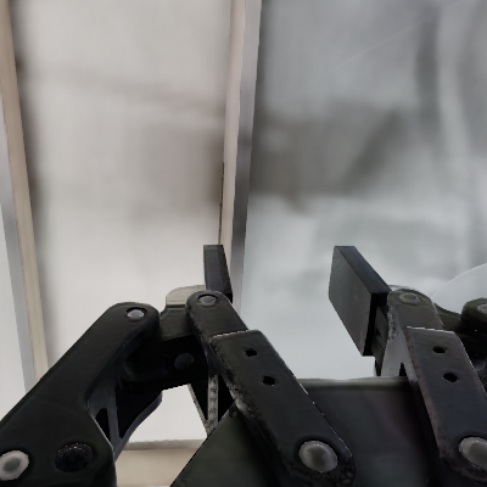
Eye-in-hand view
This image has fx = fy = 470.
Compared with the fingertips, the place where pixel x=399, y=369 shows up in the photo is lower.
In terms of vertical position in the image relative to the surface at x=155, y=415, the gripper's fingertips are further up.
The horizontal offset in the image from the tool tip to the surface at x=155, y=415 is 51 mm to the left.
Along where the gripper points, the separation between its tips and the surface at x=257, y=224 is 50 mm.
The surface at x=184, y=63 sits 89 mm from the gripper's fingertips.
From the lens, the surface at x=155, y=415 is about 255 mm away.
